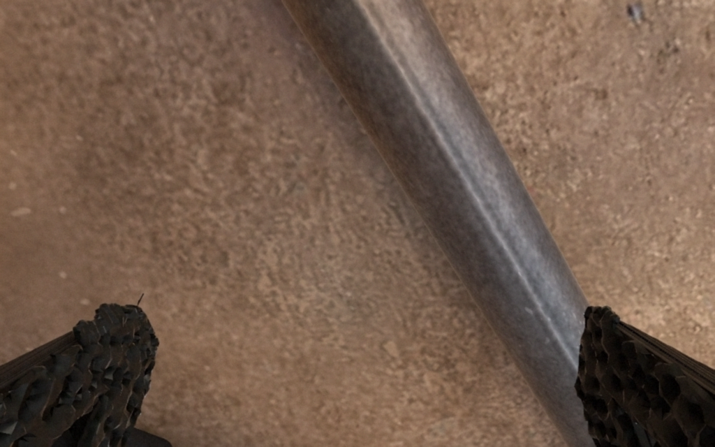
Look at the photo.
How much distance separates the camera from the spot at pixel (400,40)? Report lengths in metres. Estimated at 0.202 m.
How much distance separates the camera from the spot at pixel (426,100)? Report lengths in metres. Estimated at 0.210 m.
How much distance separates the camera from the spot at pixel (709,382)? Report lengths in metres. Estimated at 0.065 m.
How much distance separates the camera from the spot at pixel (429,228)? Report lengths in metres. Estimated at 0.251 m.
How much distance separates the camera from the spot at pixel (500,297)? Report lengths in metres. Estimated at 0.247 m.
